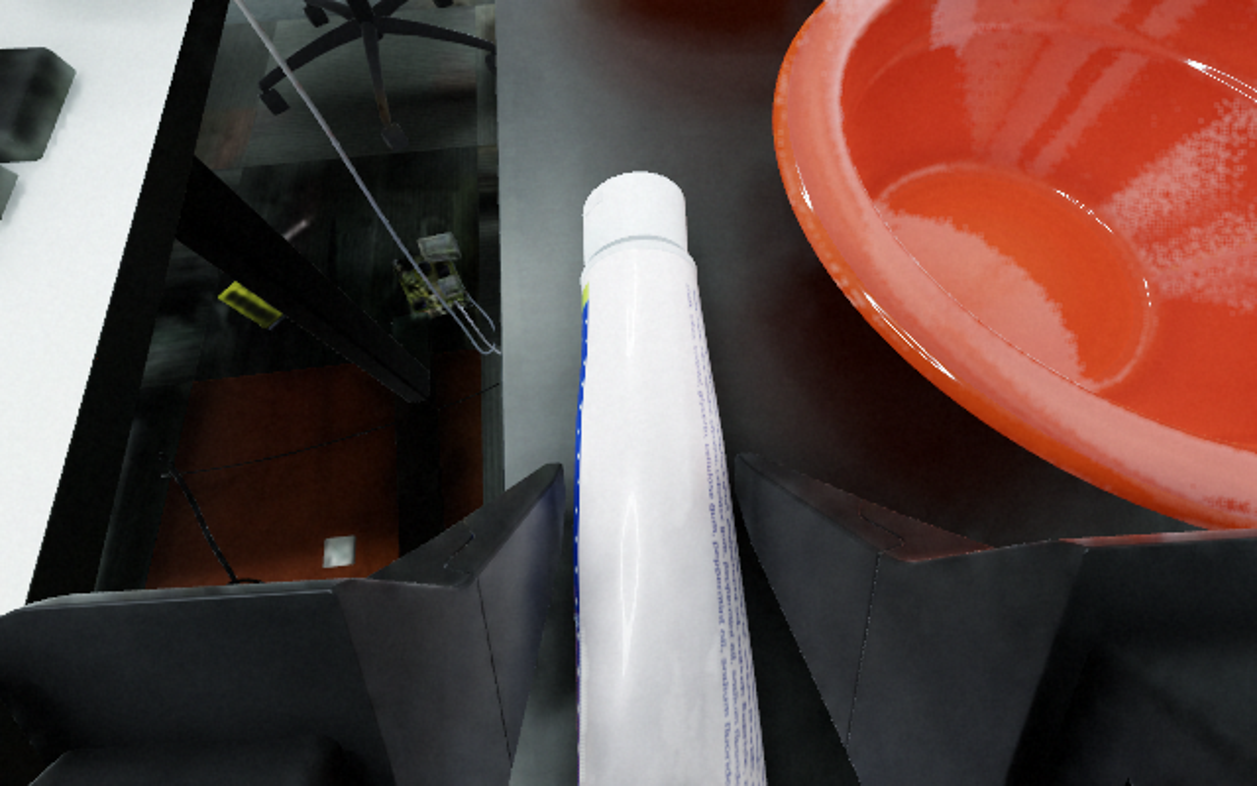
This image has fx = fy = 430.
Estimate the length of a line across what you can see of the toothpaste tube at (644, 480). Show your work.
True span ≈ 3.4 cm
Endpoints: (573, 482), (728, 478)
Span in pixels = √((728 - 573)² + (482 - 478)²) = 155 px
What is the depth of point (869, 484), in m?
0.118
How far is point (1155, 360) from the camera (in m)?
0.127
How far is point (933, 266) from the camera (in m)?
0.142
